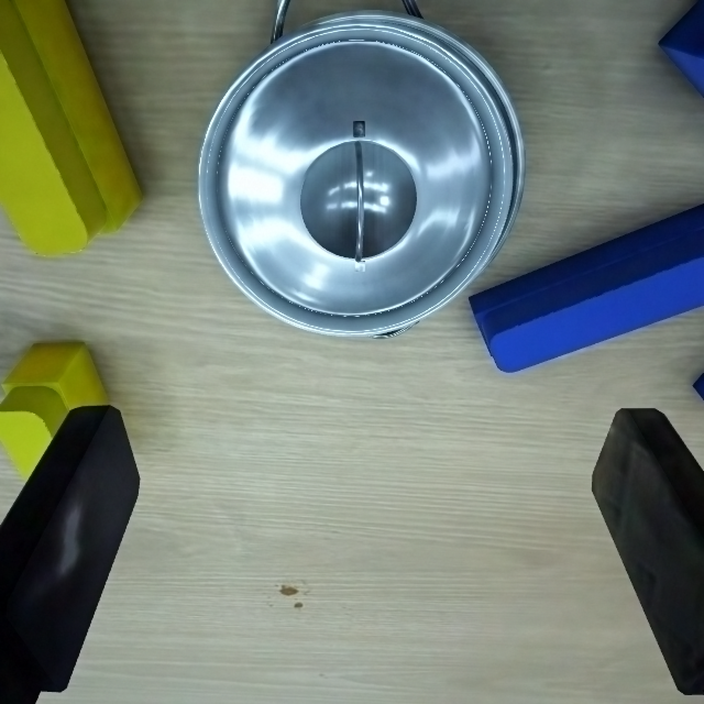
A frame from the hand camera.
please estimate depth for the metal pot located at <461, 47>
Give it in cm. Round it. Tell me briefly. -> It's roughly 18 cm from the lens.
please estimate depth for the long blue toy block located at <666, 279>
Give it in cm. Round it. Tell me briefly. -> It's roughly 25 cm from the lens.
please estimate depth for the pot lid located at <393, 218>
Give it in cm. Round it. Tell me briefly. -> It's roughly 22 cm from the lens.
